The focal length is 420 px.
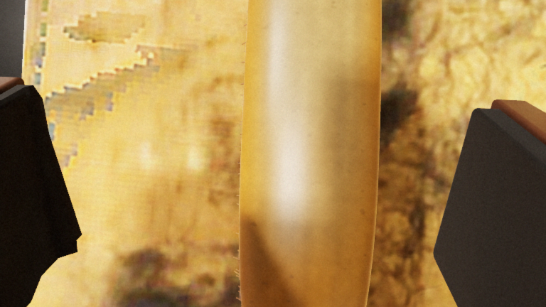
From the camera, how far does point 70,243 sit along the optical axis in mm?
63

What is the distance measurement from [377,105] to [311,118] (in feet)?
0.054

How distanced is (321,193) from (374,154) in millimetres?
16

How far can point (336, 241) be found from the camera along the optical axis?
9.2cm

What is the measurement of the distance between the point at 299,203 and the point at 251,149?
0.016 m

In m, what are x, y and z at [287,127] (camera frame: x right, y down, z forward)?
(0.003, -0.006, 0.092)

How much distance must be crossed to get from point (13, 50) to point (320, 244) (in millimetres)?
784

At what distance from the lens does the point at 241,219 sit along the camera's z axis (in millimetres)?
97

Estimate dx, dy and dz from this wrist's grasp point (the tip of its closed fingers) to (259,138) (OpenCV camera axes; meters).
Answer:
(-0.001, -0.007, 0.033)

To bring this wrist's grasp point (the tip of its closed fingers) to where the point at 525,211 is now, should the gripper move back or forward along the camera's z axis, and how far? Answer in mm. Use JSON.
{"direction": "back", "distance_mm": 18}

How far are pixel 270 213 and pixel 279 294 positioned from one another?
18mm

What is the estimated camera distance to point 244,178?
0.315 ft

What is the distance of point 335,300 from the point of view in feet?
0.306

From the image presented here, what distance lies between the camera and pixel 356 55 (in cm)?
9.4

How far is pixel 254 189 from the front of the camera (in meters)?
0.094

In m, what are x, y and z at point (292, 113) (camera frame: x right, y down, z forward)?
(0.004, -0.009, 0.092)

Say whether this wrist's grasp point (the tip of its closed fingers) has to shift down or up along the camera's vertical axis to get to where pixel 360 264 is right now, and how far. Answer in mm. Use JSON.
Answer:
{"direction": "down", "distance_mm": 22}

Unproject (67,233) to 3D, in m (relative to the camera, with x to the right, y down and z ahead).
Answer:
(-0.031, 0.012, 0.062)

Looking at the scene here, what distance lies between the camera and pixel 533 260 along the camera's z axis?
41 millimetres

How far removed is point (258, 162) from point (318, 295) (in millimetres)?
33

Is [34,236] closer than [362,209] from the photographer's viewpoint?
Yes

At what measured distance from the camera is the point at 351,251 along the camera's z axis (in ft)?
0.306

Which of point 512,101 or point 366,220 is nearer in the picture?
point 512,101

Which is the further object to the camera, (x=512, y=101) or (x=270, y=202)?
(x=270, y=202)

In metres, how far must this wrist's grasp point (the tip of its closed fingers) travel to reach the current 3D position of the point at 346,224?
0.039
